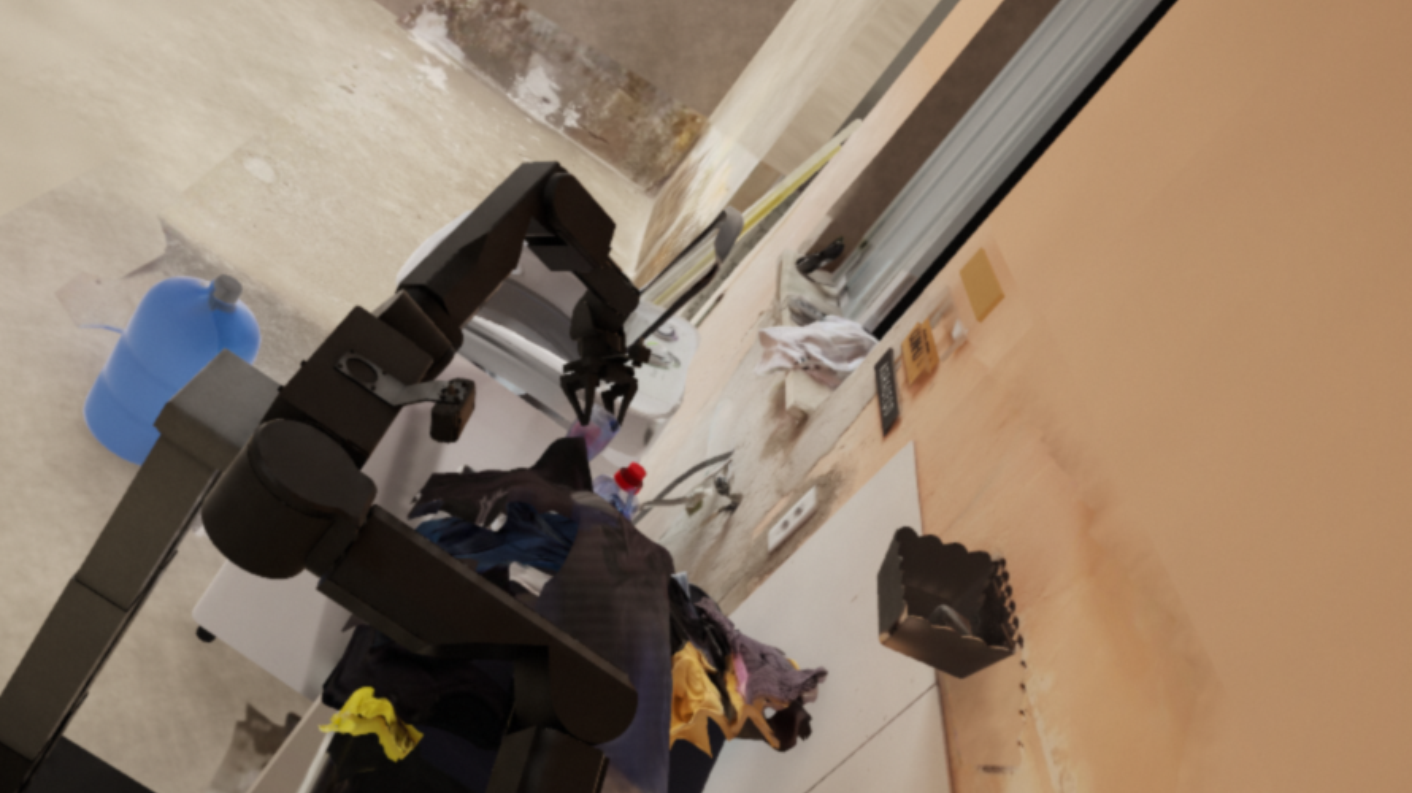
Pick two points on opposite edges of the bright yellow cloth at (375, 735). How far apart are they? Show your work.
Actual size ≈ 9.0 cm
Edge pixels: (344, 705), (398, 758)
Apparent size = √((398 − 344)² + (758 − 705)²) = 76 px
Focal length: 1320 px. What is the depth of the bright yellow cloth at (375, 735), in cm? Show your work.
Distance from the camera = focal length × actual size ÷ apparent size = 1320 × 9.0 ÷ 76 = 156.3 cm
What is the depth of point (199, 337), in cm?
293.8
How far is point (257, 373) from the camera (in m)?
1.543
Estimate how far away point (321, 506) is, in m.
1.232
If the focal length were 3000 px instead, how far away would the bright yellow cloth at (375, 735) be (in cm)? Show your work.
Distance from the camera = focal length × actual size ÷ apparent size = 3000 × 9.0 ÷ 76 = 355.3 cm
